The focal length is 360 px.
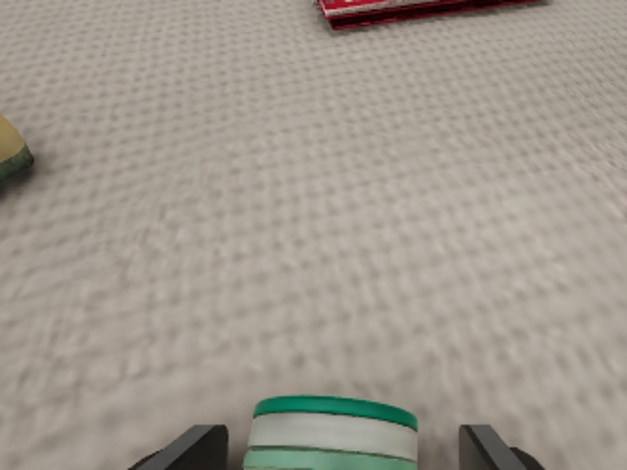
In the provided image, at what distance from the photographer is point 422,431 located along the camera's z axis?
99 mm

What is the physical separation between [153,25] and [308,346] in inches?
10.03

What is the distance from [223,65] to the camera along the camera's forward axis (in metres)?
0.230

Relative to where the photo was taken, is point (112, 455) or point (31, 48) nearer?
point (112, 455)

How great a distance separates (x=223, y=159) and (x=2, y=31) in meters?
0.218

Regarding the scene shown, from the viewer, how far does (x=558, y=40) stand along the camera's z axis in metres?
0.211

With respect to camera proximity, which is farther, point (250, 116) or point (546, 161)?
point (250, 116)

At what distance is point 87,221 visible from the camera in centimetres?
16.5

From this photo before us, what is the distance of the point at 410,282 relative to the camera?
0.414 feet

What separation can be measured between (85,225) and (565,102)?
23.5 cm

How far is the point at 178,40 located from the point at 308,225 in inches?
7.15

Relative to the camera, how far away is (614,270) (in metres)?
0.116

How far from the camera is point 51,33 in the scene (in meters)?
0.274

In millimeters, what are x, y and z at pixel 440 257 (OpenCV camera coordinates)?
(49, 9, 130)

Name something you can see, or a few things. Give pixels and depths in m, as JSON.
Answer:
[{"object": "feather shuttlecock", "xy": [340, 429], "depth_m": 0.069}]

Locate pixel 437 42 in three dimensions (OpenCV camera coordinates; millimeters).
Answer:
(82, -124, 222)

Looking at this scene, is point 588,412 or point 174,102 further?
point 174,102

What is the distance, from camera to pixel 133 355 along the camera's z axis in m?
0.126
